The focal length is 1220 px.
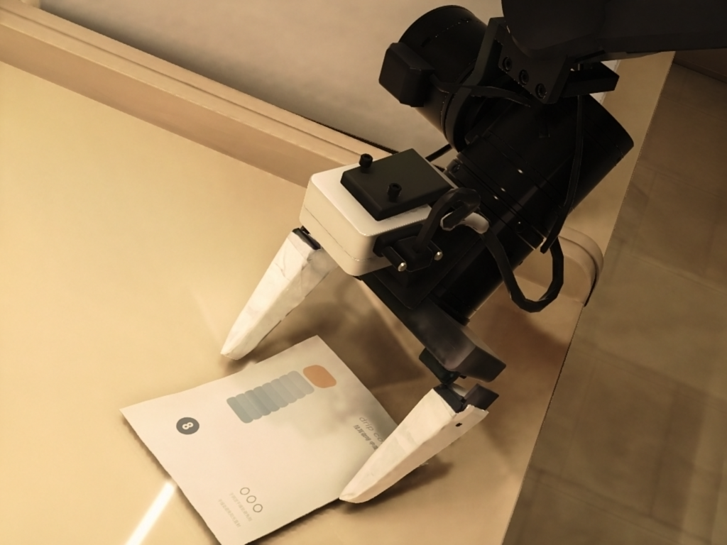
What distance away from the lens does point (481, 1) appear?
0.716 metres

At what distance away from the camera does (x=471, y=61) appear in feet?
1.933

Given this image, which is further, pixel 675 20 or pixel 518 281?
pixel 518 281

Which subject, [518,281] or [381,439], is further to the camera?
[518,281]

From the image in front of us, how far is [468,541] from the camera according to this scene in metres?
0.585

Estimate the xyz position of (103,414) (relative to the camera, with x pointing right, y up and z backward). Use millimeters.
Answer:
(-126, -69, -591)

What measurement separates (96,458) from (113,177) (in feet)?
0.703

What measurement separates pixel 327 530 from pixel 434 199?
167 millimetres

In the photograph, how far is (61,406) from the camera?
0.589 m

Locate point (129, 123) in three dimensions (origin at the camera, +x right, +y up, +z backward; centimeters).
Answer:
(-14.8, 9.4, -77.2)

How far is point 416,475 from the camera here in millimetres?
608

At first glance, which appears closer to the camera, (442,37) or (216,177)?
(442,37)

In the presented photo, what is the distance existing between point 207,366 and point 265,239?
11.2 cm

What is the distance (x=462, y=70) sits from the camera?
58.9 cm

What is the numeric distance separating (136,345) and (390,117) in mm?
242

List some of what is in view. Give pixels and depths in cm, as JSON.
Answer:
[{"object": "white packet", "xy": [238, 472], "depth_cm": 56.9}]

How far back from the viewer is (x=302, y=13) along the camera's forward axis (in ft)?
2.471

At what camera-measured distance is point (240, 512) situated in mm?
554
